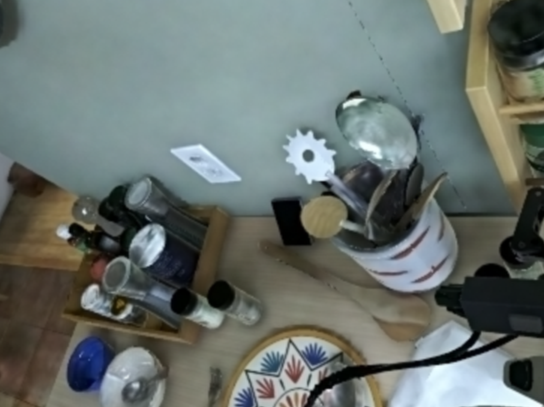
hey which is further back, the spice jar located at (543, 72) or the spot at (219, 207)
Of the spice jar located at (543, 72) and the spot at (219, 207), the more remote from the camera is the spot at (219, 207).
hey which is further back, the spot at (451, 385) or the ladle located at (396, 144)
Of the spot at (451, 385) and the ladle located at (396, 144), the more remote from the camera is the spot at (451, 385).
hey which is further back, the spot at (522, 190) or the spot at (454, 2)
Of the spot at (522, 190) and the spot at (454, 2), the more remote from the camera is the spot at (522, 190).
